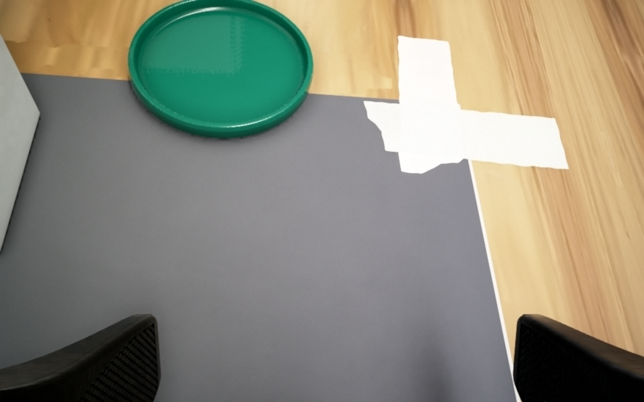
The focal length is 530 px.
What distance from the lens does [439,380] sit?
19.3 cm

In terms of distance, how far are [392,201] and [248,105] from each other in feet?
0.258

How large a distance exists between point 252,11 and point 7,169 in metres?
0.140

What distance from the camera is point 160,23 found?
0.259 meters

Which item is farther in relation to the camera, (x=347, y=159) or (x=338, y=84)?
(x=338, y=84)

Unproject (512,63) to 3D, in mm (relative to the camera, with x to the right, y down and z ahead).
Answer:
(102, -74, 284)

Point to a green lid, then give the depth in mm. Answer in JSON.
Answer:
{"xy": [271, 73], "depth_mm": 254}

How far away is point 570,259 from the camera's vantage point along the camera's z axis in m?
0.226

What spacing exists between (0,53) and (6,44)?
6.7 centimetres

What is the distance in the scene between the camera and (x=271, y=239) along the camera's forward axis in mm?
212

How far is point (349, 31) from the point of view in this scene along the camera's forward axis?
0.919 feet

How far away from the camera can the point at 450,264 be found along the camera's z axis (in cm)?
21.7

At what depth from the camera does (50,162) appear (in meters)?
0.217

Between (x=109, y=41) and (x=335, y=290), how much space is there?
0.536ft

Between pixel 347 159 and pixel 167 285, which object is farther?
pixel 347 159

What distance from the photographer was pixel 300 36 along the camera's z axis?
0.261 meters

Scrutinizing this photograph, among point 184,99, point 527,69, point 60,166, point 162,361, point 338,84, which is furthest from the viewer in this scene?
point 527,69

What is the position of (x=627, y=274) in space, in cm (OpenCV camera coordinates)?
(13.1, 3.1, 22.6)
